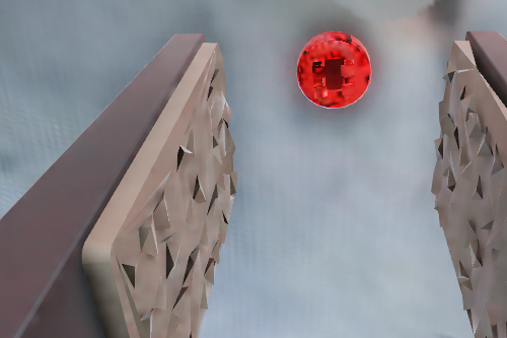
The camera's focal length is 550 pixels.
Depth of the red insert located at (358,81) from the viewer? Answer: 97 mm.
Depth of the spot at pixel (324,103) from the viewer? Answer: 99 mm.
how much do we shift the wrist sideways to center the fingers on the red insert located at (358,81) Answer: Right: 5 mm.
